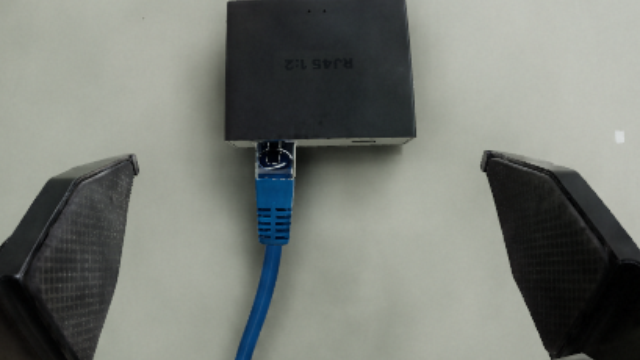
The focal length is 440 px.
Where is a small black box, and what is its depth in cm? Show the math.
Pixel: (323, 71)
Endpoints: (225, 71), (413, 71)
Apparent size = 413 - 225 = 188 px
Real size ≈ 5.6 cm
Depth = focal length · real size / apparent size = 440 · 5.6 / 188 = 13.1 cm
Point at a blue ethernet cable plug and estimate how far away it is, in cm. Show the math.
Pixel: (269, 169)
Endpoints: (255, 193), (294, 193)
Apparent size = 294 - 255 = 39 px
Real size ≈ 1.2 cm
Depth = focal length · real size / apparent size = 440 · 1.2 / 39 = 13.5 cm
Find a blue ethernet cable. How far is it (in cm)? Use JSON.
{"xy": [268, 262], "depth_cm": 13.4}
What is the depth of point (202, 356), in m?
0.140
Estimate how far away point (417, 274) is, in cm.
13.7
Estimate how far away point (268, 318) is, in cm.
14.0
